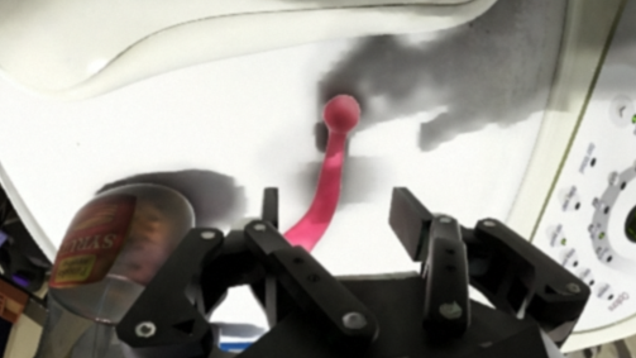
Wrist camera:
[request] How far does the pink utensil at [307, 230] sit from the gripper fingertips? In centimetres, please.
[reply] Around 7.1cm
[request] gripper axis vs pixel [196, 58]: inside 5cm?
[reply] No
[request] For alignment with pixel [46, 251], what lateral step should the arm take? In centimetres, please.
[reply] 28.0cm to the left
